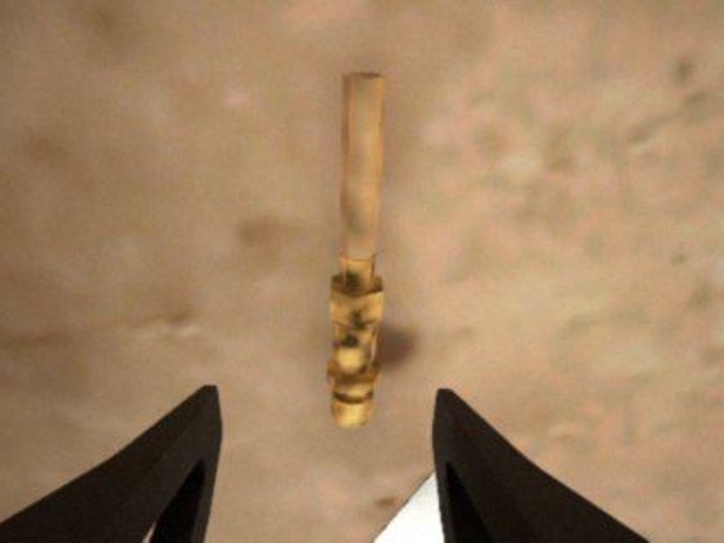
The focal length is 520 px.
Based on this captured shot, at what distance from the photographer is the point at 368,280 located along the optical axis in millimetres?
148

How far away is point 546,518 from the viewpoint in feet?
0.211

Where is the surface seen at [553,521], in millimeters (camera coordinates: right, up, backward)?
(23, -30, -64)

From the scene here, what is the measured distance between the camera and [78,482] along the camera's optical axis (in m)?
0.069

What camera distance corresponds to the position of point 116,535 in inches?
2.50

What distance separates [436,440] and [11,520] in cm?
7.7

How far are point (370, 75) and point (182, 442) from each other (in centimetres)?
9.4

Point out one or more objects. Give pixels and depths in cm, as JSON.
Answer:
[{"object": "brass fitting", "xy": [368, 92], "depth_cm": 12.2}]

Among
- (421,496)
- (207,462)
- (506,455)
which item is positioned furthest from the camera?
(421,496)

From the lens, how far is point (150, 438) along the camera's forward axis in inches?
3.25

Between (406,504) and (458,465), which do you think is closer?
(458,465)

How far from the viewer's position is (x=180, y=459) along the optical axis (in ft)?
0.281

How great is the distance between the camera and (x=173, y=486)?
0.083 meters

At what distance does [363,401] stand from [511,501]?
100 millimetres

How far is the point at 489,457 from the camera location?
3.14 inches

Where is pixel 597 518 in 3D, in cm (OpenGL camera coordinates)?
(2.9, -3.0, -6.5)

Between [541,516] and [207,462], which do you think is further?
[207,462]
